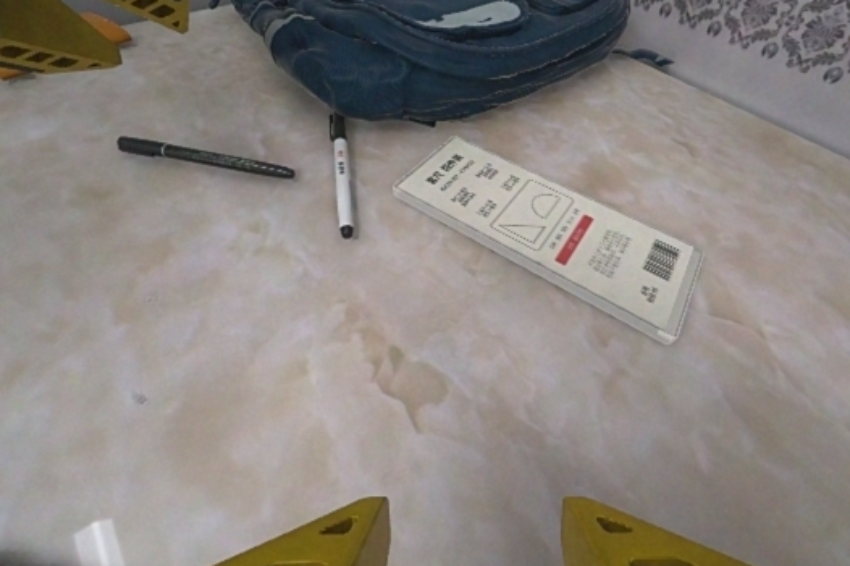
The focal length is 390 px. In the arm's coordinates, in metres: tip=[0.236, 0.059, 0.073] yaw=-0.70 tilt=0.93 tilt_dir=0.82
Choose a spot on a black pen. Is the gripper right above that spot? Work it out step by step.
Black pen: at (272, 170)
Spot straight below the gripper: (457, 535)
Error right in the picture ~ -0.138 m
Error up in the picture ~ 0.207 m
Picture right, in the arm's axes = (cos(yaw), sin(yaw)) = (cos(-0.70), sin(-0.70)) = (0.765, -0.644)
Picture up, in the arm's axes = (-sin(yaw), cos(yaw)) = (0.644, 0.765)
Move = error right * picture right + error up * picture up = -0.138 * (0.765, -0.644) + 0.207 * (0.644, 0.765) = (0.028, 0.247) m
Goal = tip + move = (0.236, 0.059) + (0.028, 0.247) = (0.264, 0.306) m
Distance to move = sqrt(0.028**2 + 0.247**2) = 0.249 m
Lined up (within 0.02 m)? 0.249 >= 0.02, so no
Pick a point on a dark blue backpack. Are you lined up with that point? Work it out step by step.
Dark blue backpack: at (367, 13)
Spot straight below the gripper: (457, 535)
Error right in the picture ~ -0.079 m
Error up in the picture ~ 0.318 m
Picture right, in the arm's axes = (cos(yaw), sin(yaw)) = (cos(-0.70), sin(-0.70)) = (0.765, -0.644)
Picture up, in the arm's axes = (-sin(yaw), cos(yaw)) = (0.644, 0.765)
Move = error right * picture right + error up * picture up = -0.079 * (0.765, -0.644) + 0.318 * (0.644, 0.765) = (0.144, 0.294) m
Goal = tip + move = (0.236, 0.059) + (0.144, 0.294) = (0.380, 0.353) m
Distance to move = sqrt(0.144**2 + 0.294**2) = 0.327 m
Lined up (within 0.02 m)? 0.327 >= 0.02, so no
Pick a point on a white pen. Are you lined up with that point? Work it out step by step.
White pen: at (348, 227)
Spot straight below the gripper: (457, 535)
Error right in the picture ~ -0.075 m
Error up in the picture ~ 0.157 m
Picture right, in the arm's axes = (cos(yaw), sin(yaw)) = (cos(-0.70), sin(-0.70)) = (0.765, -0.644)
Picture up, in the arm's axes = (-sin(yaw), cos(yaw)) = (0.644, 0.765)
Move = error right * picture right + error up * picture up = -0.075 * (0.765, -0.644) + 0.157 * (0.644, 0.765) = (0.044, 0.168) m
Goal = tip + move = (0.236, 0.059) + (0.044, 0.168) = (0.280, 0.227) m
Distance to move = sqrt(0.044**2 + 0.168**2) = 0.174 m
Lined up (within 0.02 m)? 0.174 >= 0.02, so no
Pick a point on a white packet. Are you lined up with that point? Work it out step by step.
White packet: at (624, 259)
Spot straight below the gripper: (457, 535)
Error right in the picture ~ 0.103 m
Error up in the picture ~ 0.139 m
Picture right, in the arm's axes = (cos(yaw), sin(yaw)) = (cos(-0.70), sin(-0.70)) = (0.765, -0.644)
Picture up, in the arm's axes = (-sin(yaw), cos(yaw)) = (0.644, 0.765)
Move = error right * picture right + error up * picture up = 0.103 * (0.765, -0.644) + 0.139 * (0.644, 0.765) = (0.168, 0.040) m
Goal = tip + move = (0.236, 0.059) + (0.168, 0.040) = (0.404, 0.099) m
Distance to move = sqrt(0.168**2 + 0.040**2) = 0.173 m
Lined up (within 0.02 m)? 0.173 >= 0.02, so no
